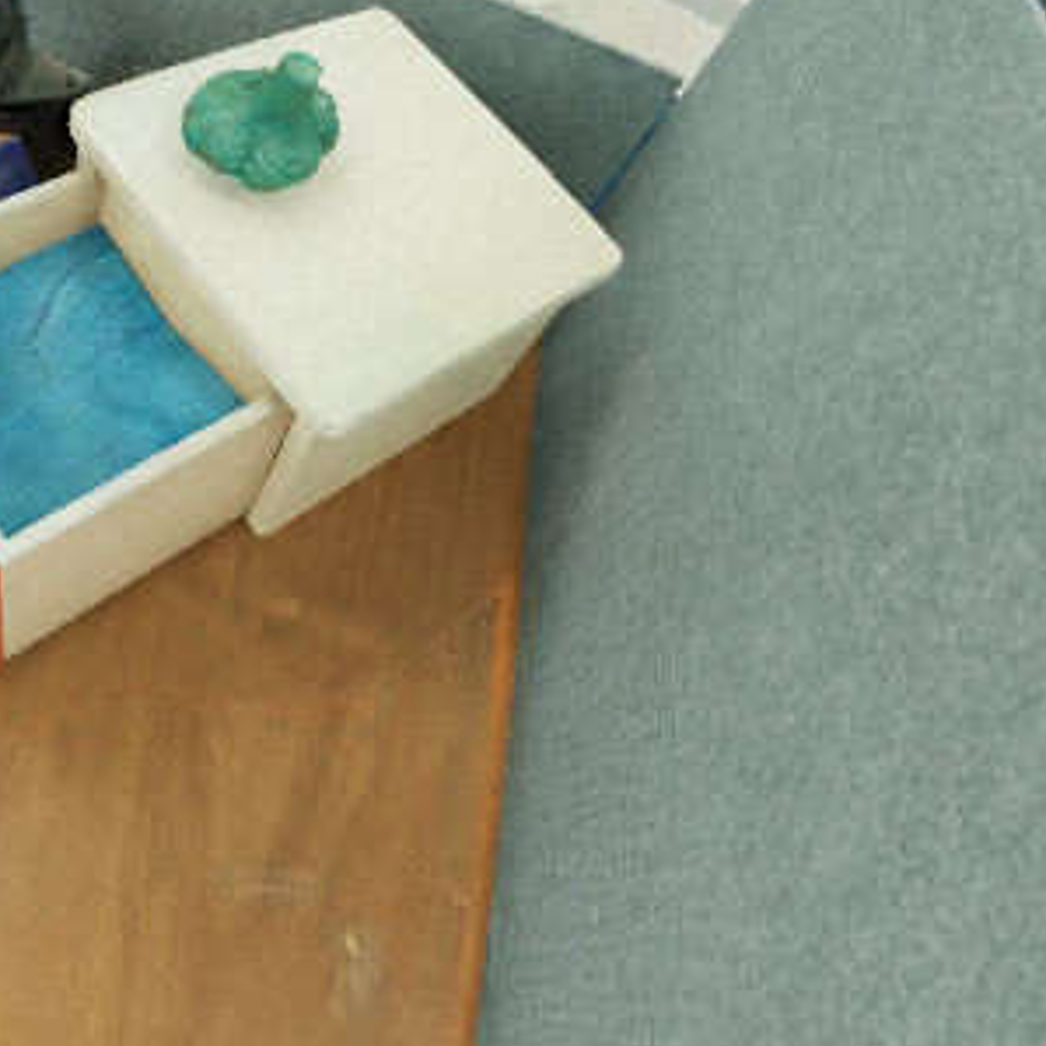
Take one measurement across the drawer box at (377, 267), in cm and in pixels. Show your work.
Real size ≈ 17.0 cm
Opposite edges: (267, 38), (450, 419)
Size in the image = √((450 − 267)² + (419 − 38)²) = 423 px
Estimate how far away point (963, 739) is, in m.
0.187
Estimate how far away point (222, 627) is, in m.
0.381
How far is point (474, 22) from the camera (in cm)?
42.9
